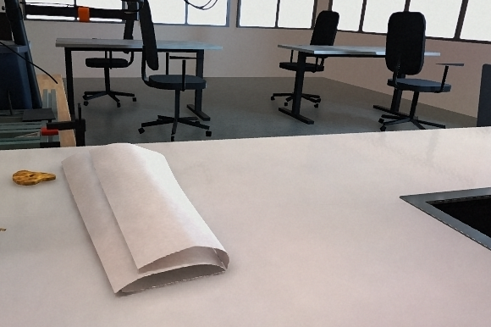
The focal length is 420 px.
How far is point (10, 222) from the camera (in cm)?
31.7
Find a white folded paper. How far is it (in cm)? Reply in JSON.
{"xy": [142, 202], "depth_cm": 31.2}
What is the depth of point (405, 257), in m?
0.292
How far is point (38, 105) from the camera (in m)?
1.038
